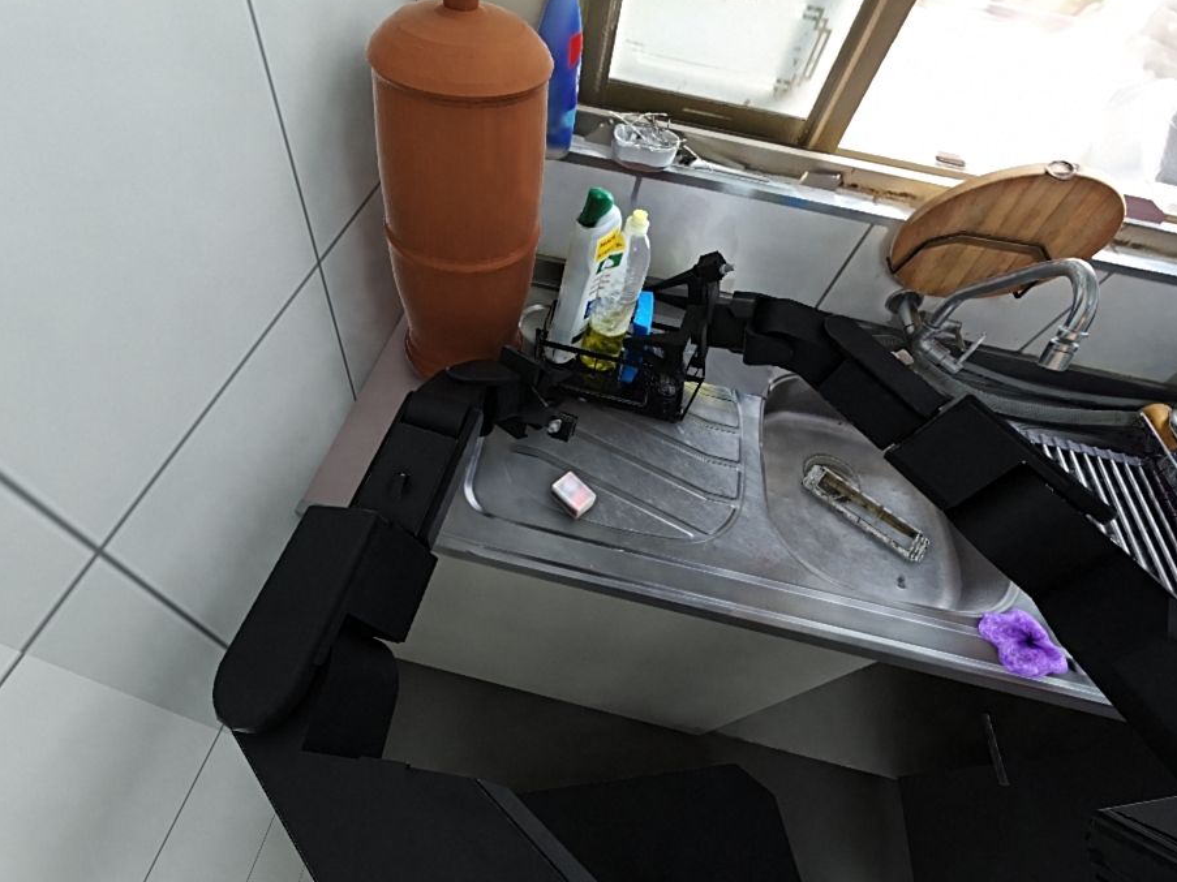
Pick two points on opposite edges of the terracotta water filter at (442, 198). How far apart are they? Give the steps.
True span: about 17.1 cm
Endpoints: (383, 194), (539, 207)
Apparent span = sqrt((539 - 383)^2 + (207 - 194)^2) = 157 px
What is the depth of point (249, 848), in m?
0.76
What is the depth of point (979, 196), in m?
0.65
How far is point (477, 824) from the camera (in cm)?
29.7
